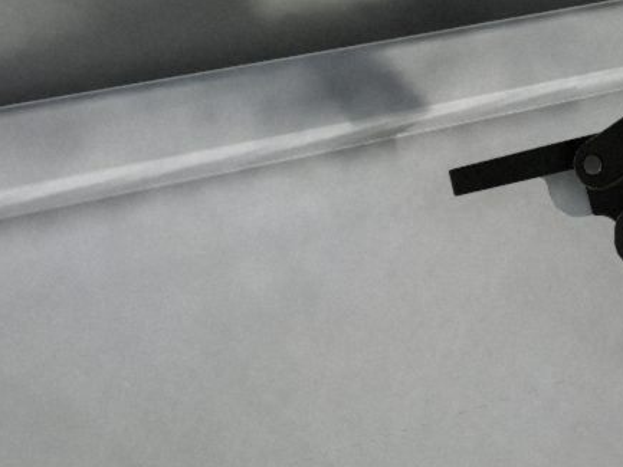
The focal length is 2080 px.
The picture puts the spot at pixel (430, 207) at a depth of 55.2 cm.
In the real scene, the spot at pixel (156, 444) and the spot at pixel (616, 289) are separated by 15.2 cm, point to point.
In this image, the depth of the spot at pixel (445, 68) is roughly 54.3 cm.
